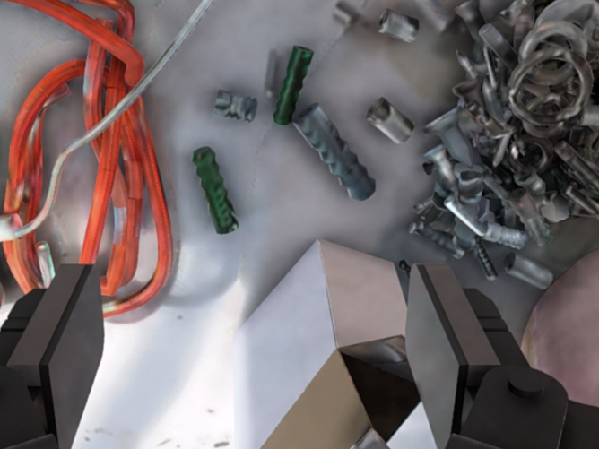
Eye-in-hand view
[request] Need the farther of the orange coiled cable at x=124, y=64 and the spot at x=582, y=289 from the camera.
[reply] The spot at x=582, y=289
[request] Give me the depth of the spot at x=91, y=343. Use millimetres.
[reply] Around 145 millimetres
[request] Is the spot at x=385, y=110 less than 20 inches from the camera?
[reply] Yes
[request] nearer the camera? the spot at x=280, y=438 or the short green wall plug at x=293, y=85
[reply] The spot at x=280, y=438
